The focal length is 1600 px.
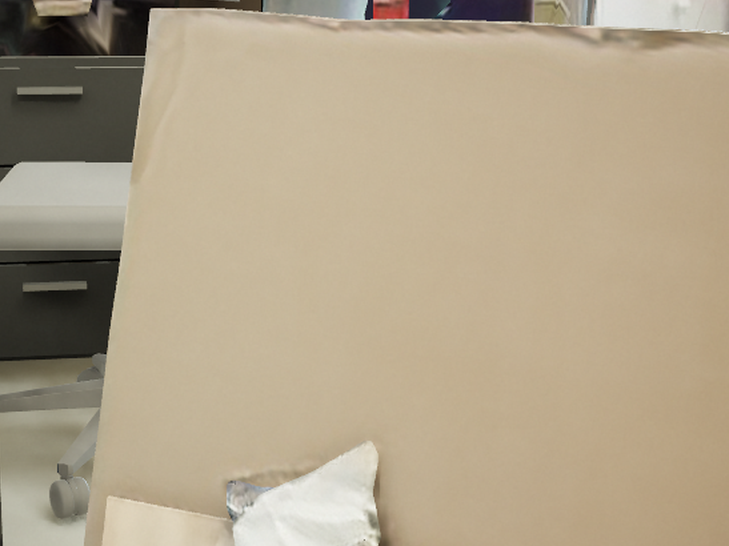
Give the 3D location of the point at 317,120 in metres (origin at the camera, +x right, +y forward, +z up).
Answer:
(-0.012, 0.427, 0.041)

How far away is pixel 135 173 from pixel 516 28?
122 mm

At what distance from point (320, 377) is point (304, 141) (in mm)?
63

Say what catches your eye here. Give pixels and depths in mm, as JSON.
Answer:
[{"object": "crumpled silvery wrapping", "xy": [267, 542], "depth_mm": 420}]

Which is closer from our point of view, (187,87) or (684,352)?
(684,352)

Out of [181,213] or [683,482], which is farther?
[181,213]

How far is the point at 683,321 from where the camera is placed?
0.38 m

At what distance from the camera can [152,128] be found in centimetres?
45.3

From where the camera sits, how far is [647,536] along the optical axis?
0.38 meters

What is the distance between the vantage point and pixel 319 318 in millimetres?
426

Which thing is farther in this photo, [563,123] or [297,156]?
[297,156]

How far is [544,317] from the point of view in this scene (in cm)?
39.5

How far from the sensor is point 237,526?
1.410 ft

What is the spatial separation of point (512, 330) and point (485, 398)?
0.061ft

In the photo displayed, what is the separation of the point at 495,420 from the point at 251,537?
0.247ft

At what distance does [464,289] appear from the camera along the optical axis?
1.330 feet

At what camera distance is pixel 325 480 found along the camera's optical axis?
0.42 m

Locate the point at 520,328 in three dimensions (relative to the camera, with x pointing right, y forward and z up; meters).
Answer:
(0.039, 0.398, -0.014)
